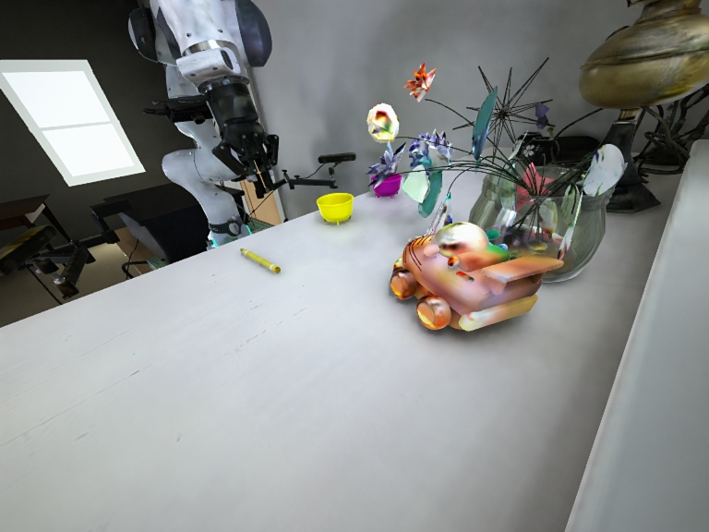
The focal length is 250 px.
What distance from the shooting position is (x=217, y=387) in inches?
7.14

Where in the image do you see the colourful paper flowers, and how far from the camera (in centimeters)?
[575, 201], 19.1 centimeters

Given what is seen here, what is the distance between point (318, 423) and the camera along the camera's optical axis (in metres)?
0.15

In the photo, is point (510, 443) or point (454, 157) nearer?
point (510, 443)

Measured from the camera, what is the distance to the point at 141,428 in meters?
0.16

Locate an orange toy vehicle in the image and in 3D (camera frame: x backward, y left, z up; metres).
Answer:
(453, 287), at (-0.184, -0.072, -0.016)

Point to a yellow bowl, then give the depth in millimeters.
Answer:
(332, 202), 429 millimeters

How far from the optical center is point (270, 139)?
491 mm

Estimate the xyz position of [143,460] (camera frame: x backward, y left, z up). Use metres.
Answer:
(-0.146, 0.123, -0.113)

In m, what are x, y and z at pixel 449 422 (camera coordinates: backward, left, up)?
(-0.148, -0.056, -0.092)

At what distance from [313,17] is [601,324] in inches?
60.06

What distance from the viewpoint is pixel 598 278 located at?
0.785 feet

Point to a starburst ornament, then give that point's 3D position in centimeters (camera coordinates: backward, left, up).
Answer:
(499, 115), at (-63.3, -36.6, 37.7)

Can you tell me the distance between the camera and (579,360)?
0.564 feet

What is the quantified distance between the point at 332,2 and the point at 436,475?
1477 millimetres

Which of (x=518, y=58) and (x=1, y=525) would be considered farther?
(x=518, y=58)

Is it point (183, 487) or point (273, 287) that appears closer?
point (183, 487)

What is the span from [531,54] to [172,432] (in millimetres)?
997

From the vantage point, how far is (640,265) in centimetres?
24.9

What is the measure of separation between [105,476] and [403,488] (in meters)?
0.17

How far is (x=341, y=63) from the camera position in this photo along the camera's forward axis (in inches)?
43.84
